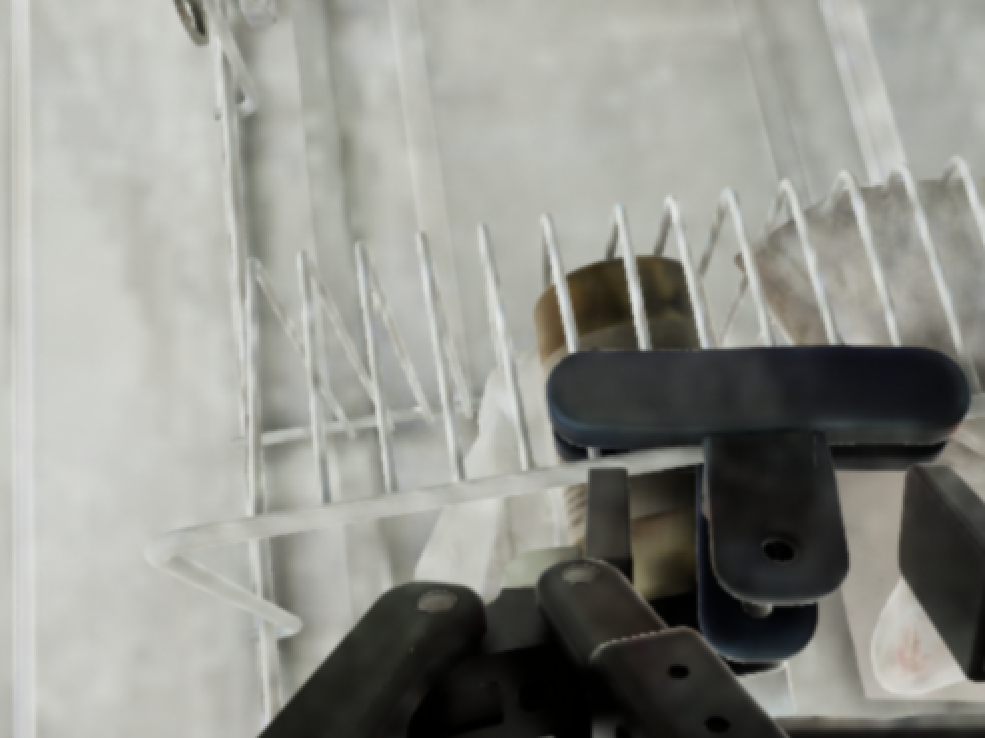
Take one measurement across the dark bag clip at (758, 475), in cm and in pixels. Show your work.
Physical size: about 6.3 cm
Endpoints: (758, 346), (758, 661)
Size in the image = 661 - 346 = 315 px
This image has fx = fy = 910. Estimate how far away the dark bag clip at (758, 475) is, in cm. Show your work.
Depth = focal length * physical size / size in the image = 910 * 6.3 / 315 = 18.2 cm
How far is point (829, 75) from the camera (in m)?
0.362
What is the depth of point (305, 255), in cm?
19.8
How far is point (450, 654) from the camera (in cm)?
10.8
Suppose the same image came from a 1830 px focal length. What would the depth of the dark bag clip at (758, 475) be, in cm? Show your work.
Depth = focal length * physical size / size in the image = 1830 * 6.3 / 315 = 36.6 cm
